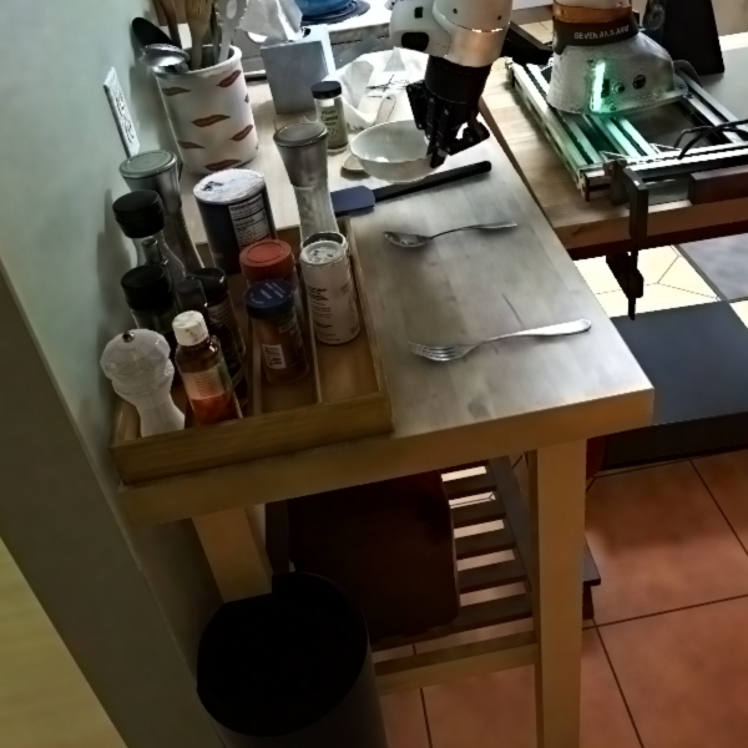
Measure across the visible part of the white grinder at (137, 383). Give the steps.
Real size ~ 5.3 cm
Opposite edges: (113, 388), (173, 376)
Size in pixels = sqrt((173 - 113)**2 + (388 - 376)**2) = 61 px
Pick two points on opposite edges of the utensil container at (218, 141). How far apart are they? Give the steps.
Real size ~ 13.4 cm
Opposite edges: (171, 124), (248, 97)
Size in pixels = sqrt((248 - 171)**2 + (124 - 97)**2) = 82 px
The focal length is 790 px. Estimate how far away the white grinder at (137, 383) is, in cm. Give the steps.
Distance = focal length * real size / size in pixels = 790 * 5.3 / 61 = 68.6 cm
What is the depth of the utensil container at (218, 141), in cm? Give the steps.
Distance = focal length * real size / size in pixels = 790 * 13.4 / 82 = 129.1 cm
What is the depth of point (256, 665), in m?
0.91
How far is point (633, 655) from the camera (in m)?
1.51
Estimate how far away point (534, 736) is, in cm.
140.5
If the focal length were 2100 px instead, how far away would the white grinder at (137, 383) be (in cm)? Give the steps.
Distance = focal length * real size / size in pixels = 2100 * 5.3 / 61 = 182.5 cm
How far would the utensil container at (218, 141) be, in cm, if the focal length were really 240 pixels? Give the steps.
Distance = focal length * real size / size in pixels = 240 * 13.4 / 82 = 39.2 cm
